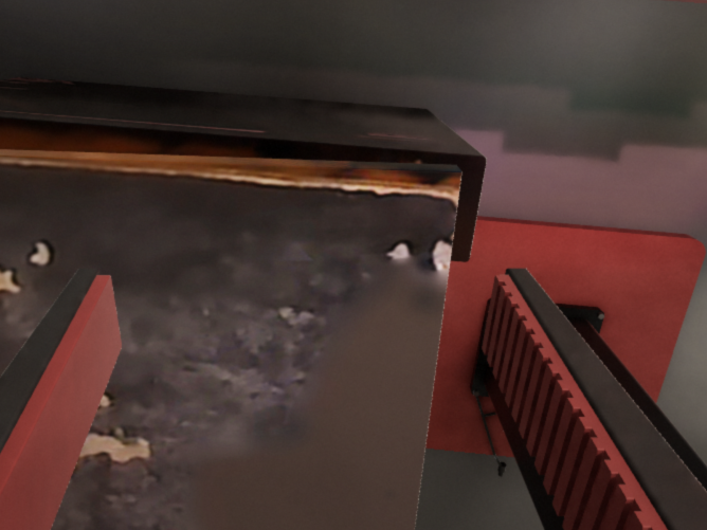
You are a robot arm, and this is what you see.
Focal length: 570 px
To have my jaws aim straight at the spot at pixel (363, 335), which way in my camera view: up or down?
Down.
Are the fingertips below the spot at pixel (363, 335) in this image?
No.
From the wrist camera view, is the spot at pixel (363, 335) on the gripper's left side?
No.
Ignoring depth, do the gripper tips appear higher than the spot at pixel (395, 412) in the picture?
Yes.
